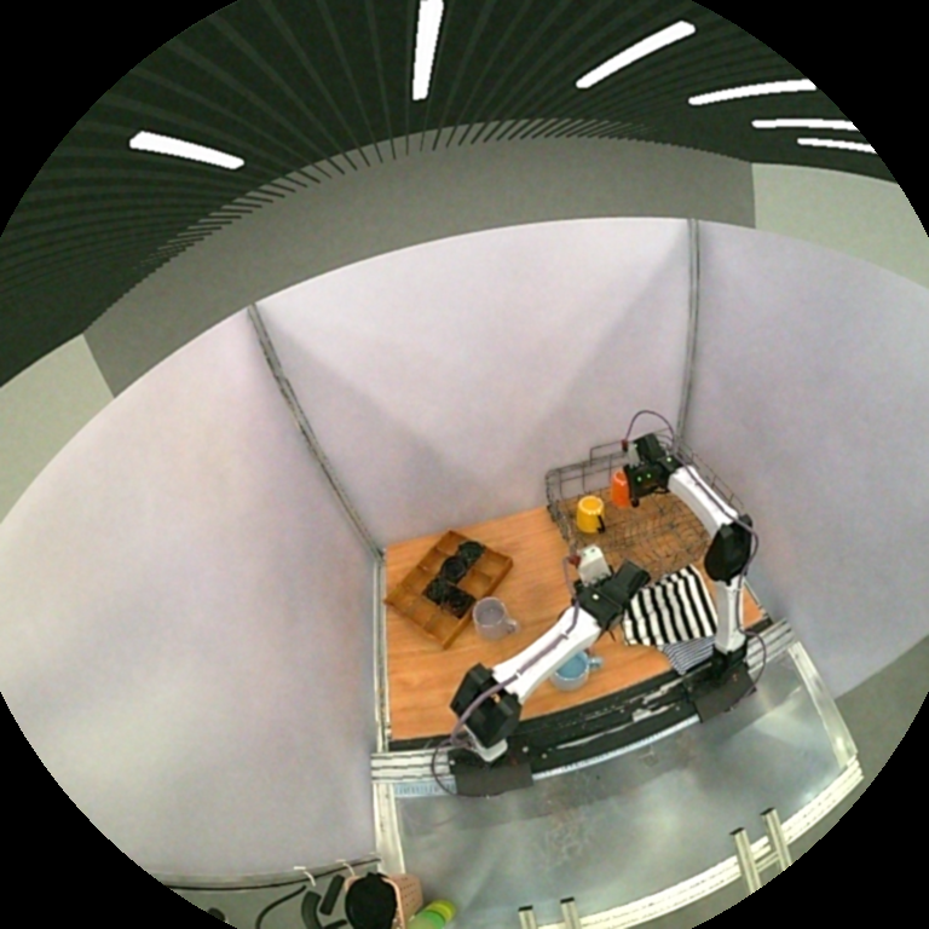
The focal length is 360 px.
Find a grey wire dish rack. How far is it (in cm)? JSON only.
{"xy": [553, 507], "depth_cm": 114.7}
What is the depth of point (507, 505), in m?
1.25
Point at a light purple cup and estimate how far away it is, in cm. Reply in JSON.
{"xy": [488, 621], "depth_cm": 95.6}
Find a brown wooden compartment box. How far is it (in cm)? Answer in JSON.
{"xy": [414, 613], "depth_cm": 102.3}
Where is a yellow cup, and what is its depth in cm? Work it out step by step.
Pixel: (586, 508)
Edges: (591, 495), (591, 531)
Span in pixels = 531 - 495 = 36 px
Real span ≈ 11.4 cm
Depth = focal length * real span / span in pixels = 360 * 11.4 / 36 = 114.0 cm
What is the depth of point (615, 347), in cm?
93.7
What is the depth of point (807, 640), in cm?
57.3
